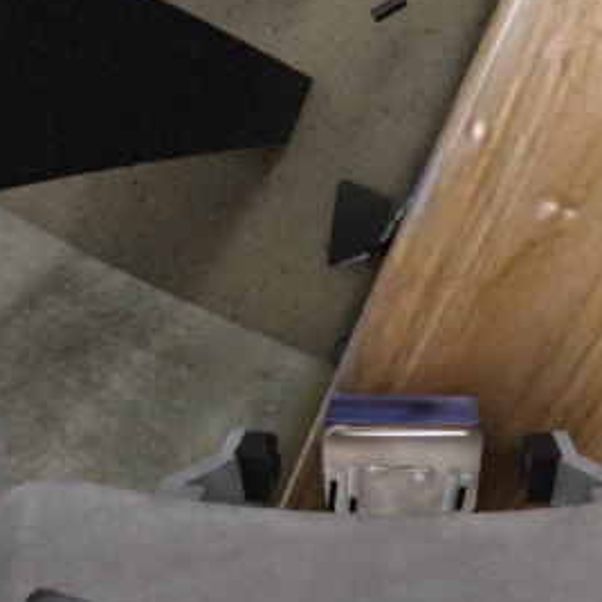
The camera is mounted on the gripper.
Where along the depth axis is the point at <439, 252>, counting from the camera? In cm, please.
=> 15.4
Length of the straight line joining the point at <430, 517> and the point at <75, 385>? In cm, please.
=> 78.7
Work out how far the point at <75, 385> is from the camera's viewpoint. In cm, please.
=> 77.8
How far into the scene is the point at <430, 517>, counting from the camera? In cm, please.
=> 10.5
In this photo, does the point at <10, 329> lie less than 50 centimeters from the point the shot was taken from? (Y/N)
=> N
The point at <439, 252> and the point at <93, 551>: distance? In cm, please.
=> 12.7
What depth does the camera see the point at <535, 582> at? In cm, please.
=> 8.1
